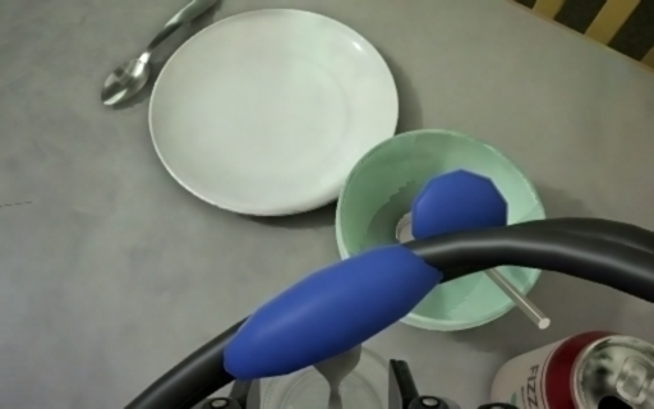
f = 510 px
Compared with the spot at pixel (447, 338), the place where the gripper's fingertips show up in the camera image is lower.
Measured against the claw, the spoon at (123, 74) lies left.
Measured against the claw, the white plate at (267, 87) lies left.
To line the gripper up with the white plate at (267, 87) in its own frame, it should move 5.2 cm left and 15.5 cm up.
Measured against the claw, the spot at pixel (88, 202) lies left.
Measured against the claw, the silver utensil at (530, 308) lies right.
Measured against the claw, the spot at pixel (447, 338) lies right.
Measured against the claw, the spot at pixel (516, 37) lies right.
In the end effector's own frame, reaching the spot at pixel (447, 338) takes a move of 8.8 cm right, 3.9 cm down and 17.0 cm forward.
